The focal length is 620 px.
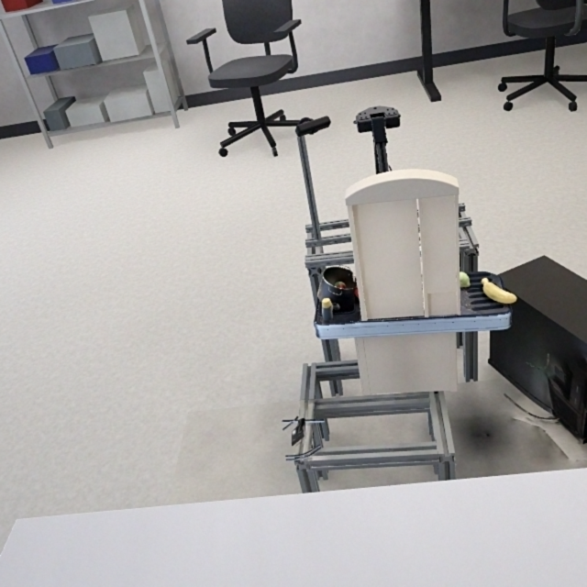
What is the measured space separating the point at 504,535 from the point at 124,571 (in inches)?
17.89

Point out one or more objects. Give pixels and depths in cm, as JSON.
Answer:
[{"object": "yellow banana", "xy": [491, 291], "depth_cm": 143.8}]

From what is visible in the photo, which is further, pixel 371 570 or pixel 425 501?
pixel 425 501

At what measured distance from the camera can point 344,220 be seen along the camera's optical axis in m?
1.88

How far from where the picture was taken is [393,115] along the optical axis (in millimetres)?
1477

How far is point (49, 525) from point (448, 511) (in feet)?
1.71

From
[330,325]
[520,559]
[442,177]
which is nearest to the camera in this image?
[520,559]

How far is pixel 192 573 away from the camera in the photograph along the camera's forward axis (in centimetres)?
73.5

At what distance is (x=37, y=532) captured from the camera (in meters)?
0.82

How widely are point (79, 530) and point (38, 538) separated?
5.4cm

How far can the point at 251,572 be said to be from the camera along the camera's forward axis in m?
0.72

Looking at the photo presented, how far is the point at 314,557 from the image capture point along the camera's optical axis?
2.382ft

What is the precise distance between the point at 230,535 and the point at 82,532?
0.20 m

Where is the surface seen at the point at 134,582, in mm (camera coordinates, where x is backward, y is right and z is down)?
(-738, -190, 345)

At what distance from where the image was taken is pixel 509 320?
55.92 inches

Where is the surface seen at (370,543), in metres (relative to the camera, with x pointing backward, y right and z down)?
(-0.728, 0.090, 0.294)

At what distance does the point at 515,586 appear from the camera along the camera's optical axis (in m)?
0.66

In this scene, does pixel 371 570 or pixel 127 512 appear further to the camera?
pixel 127 512
